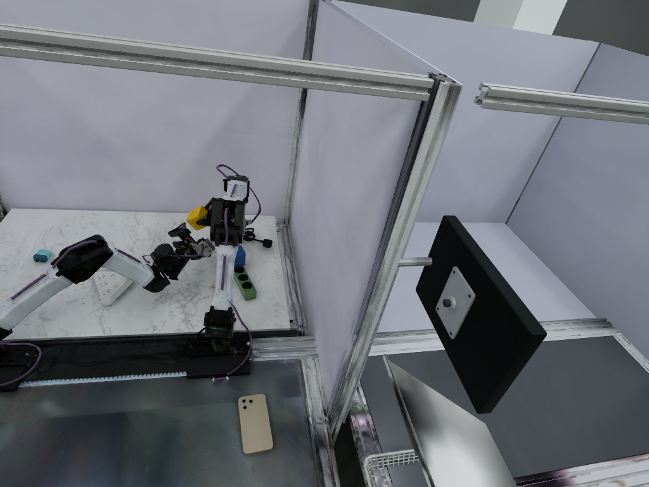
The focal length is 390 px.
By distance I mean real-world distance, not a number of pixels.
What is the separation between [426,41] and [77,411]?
66.33 inches

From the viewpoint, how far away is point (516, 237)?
6.785 feet

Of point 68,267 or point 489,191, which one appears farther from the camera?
point 489,191

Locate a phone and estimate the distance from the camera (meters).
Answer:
(261, 432), 1.031 meters

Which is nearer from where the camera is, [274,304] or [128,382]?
[128,382]

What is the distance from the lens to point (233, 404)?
1.09 meters

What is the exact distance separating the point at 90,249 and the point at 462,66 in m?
1.53

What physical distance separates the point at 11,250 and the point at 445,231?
155.9cm

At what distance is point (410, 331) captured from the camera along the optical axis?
4.672 ft

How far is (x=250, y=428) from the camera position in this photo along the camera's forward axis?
103.5cm

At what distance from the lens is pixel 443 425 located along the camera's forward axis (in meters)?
0.73

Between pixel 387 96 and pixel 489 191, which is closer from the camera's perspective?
pixel 387 96

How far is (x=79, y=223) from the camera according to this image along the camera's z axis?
1.62m

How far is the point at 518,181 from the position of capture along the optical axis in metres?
2.04

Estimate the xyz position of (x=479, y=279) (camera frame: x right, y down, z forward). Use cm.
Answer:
(25.7, 5.9, 64.2)

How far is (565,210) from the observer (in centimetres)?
183.7

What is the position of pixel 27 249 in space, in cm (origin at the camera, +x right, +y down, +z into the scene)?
(-111.6, 2.3, 145.6)

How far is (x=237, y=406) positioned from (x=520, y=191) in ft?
5.90

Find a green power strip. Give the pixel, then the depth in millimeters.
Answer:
[246,290], 1419 millimeters
